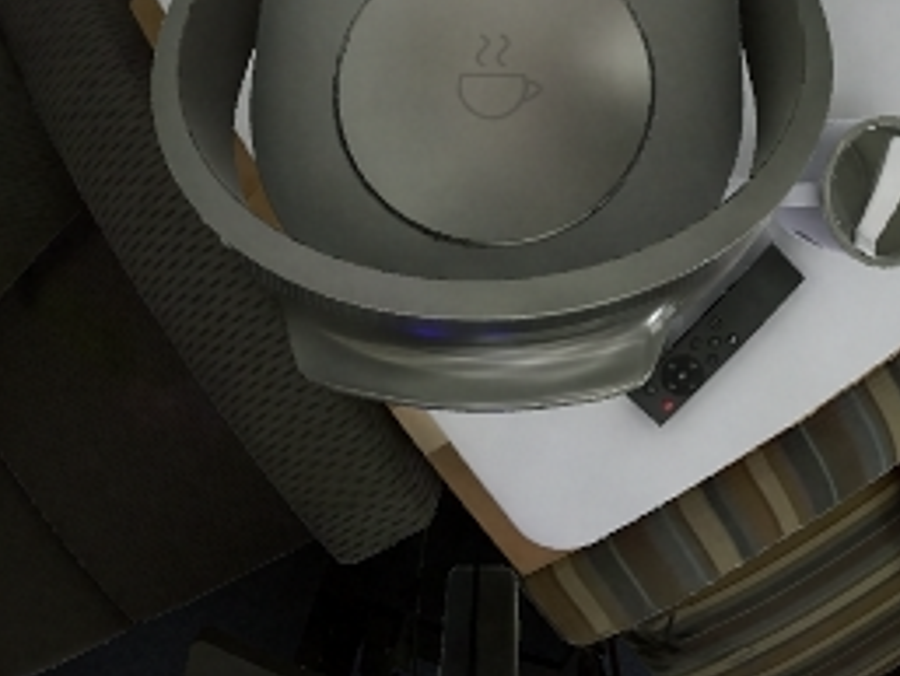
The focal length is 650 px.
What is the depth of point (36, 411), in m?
0.728
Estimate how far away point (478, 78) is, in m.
0.119
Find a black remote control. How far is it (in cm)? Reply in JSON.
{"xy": [758, 285], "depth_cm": 43.8}
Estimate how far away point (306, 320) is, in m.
0.083
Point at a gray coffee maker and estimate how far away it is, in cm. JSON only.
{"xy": [558, 169], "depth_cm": 12.0}
